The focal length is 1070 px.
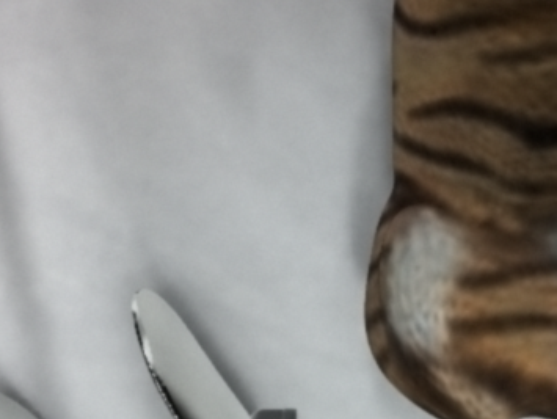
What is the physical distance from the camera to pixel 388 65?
0.258 meters

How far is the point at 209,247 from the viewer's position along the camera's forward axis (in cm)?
27.4

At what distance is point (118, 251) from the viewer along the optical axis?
0.909 feet

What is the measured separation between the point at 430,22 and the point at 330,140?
64mm

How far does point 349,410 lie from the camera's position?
0.917ft

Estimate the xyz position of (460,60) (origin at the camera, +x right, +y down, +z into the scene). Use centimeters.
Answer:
(3.4, -2.8, 20.0)

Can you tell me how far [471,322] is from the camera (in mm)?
207

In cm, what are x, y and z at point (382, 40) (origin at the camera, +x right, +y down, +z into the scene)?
(2.5, -4.1, 25.7)

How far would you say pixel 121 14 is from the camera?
0.263 meters

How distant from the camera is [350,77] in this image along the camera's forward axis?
0.852 feet

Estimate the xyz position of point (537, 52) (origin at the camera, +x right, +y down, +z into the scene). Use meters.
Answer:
(0.047, -0.028, 0.191)

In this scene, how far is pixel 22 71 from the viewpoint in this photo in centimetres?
26.9

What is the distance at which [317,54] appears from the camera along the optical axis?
0.259 m
